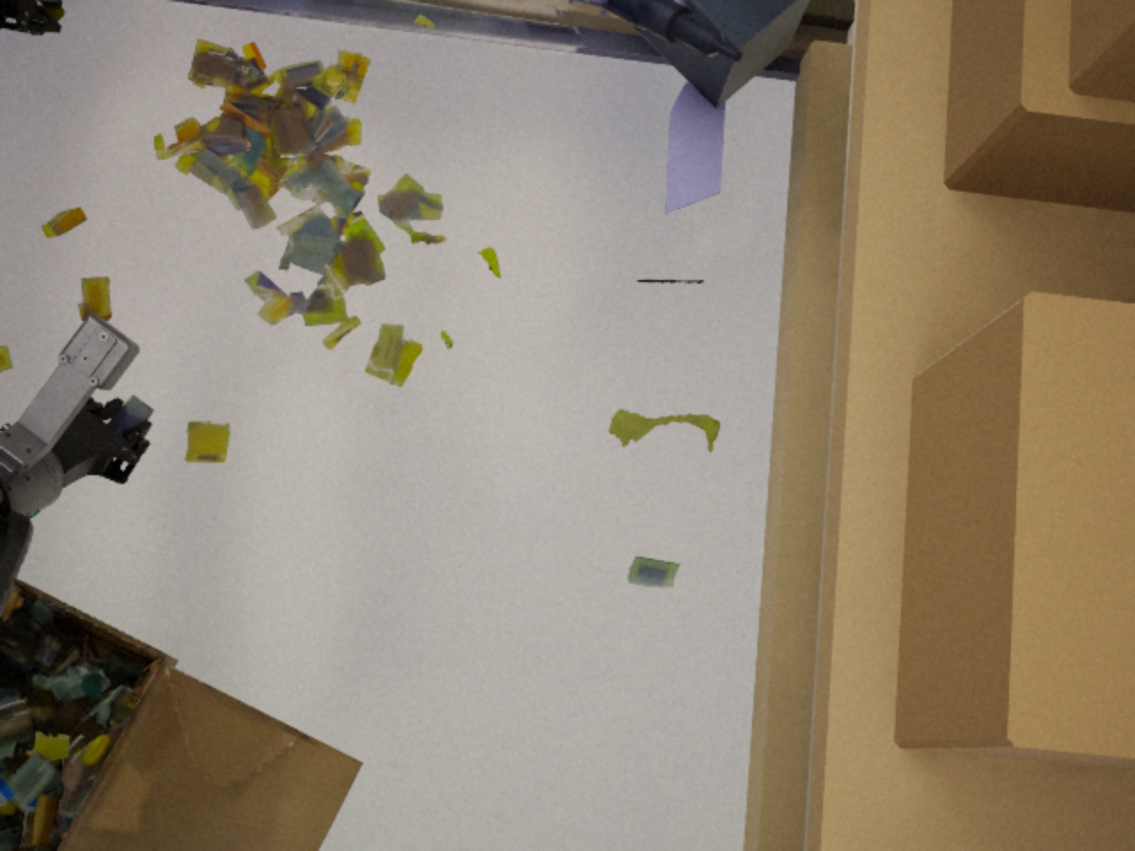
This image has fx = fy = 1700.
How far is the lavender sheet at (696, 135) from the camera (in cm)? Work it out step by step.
True size ≈ 11.5 cm
Opposite edges: (693, 203), (698, 90)
Apparent size = sqrt((698 - 693)^2 + (203 - 90)^2) = 113 px
Depth = focal length * true size / apparent size = 1700 * 11.5 / 113 = 173.0 cm
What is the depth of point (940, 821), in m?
0.741
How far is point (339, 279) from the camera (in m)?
1.574
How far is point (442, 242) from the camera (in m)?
1.590
